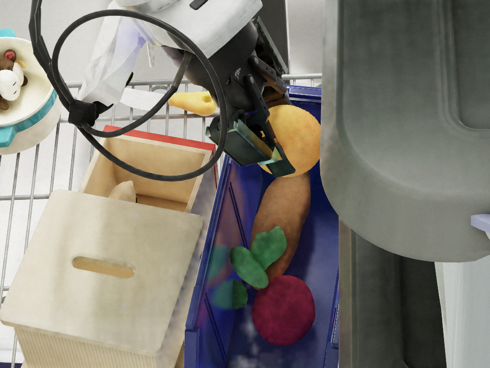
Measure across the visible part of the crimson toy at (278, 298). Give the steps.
True span ≈ 10.7 cm
Opposite edges: (255, 236), (295, 342)
Apparent span = √((295 - 255)² + (342 - 236)²) = 113 px
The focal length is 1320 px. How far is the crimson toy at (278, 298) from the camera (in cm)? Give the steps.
Distance = focal length × true span / apparent span = 1320 × 10.7 / 113 = 125.0 cm
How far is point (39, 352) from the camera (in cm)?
121.6
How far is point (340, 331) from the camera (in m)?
0.955
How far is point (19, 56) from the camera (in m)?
1.463
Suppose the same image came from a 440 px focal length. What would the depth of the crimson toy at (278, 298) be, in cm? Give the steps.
Distance = focal length × true span / apparent span = 440 × 10.7 / 113 = 41.7 cm
